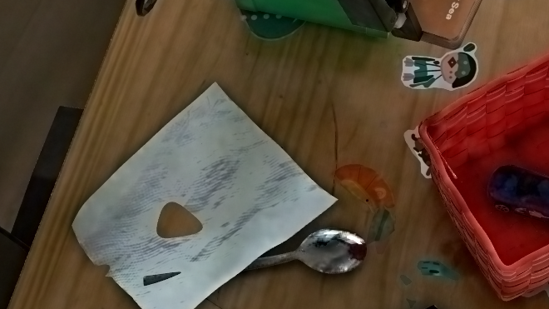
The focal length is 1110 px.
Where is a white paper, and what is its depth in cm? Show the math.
Position in the image: (112, 226)
Edge pixels: (119, 285), (274, 141)
Apparent span = √((274 − 119)² + (285 − 141)²) = 212 px
True span ≈ 15.4 cm
Depth = focal length × true span / apparent span = 1110 × 15.4 / 212 = 80.6 cm
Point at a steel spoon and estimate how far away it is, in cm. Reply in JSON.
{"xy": [327, 245], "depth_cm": 79.7}
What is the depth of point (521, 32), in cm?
89.5
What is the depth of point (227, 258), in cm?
79.9
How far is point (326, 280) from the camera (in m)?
0.799
